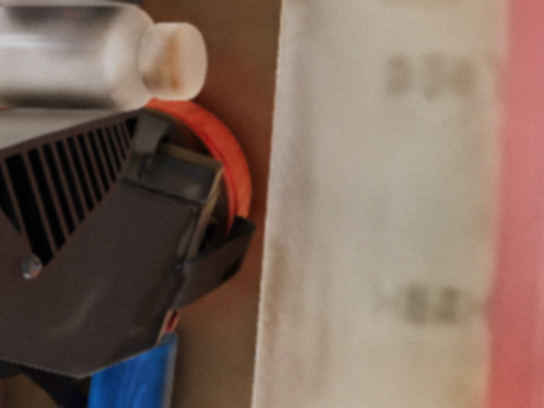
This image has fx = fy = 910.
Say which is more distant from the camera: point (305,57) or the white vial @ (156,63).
Point (305,57) is the farther one.
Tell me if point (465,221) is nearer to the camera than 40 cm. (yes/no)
Yes
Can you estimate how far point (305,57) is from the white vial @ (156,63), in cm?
~5.4 cm
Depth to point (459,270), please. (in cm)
It's 22.7 cm away.
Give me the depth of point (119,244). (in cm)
It's roughly 31.0 cm from the lens.
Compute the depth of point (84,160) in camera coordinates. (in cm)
The depth is 17.2 cm.
